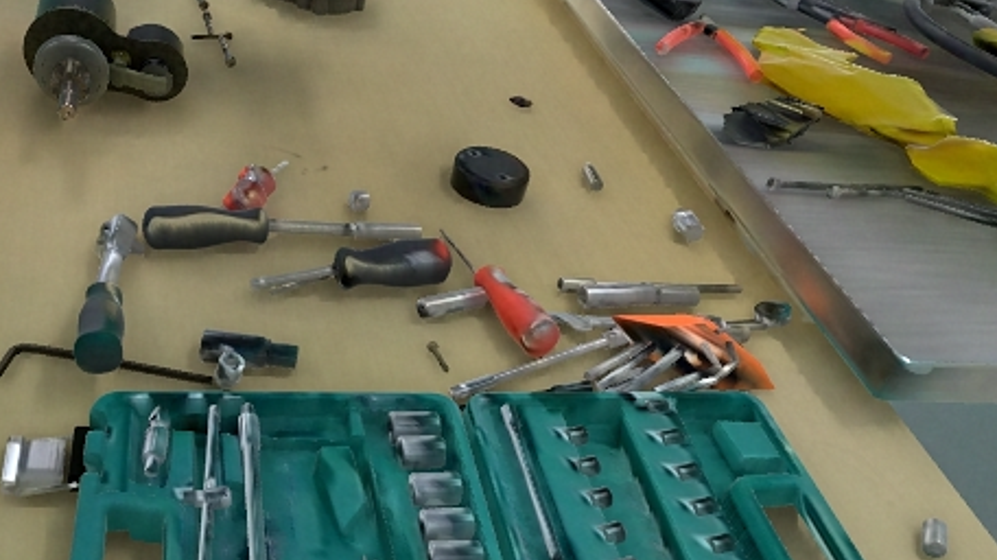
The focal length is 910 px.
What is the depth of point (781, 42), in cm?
98.1
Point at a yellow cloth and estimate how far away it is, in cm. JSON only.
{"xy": [939, 149], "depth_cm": 78.9}
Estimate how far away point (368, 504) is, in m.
0.448
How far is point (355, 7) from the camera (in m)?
0.956
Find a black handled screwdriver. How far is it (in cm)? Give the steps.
Location: (193, 219)
Edge pixels: (142, 227), (421, 227)
Apparent size = 421 - 142 = 279 px
Actual size ≈ 18.8 cm
Distance from the camera = focal length · actual size / apparent size = 910 · 18.8 / 279 = 61.3 cm
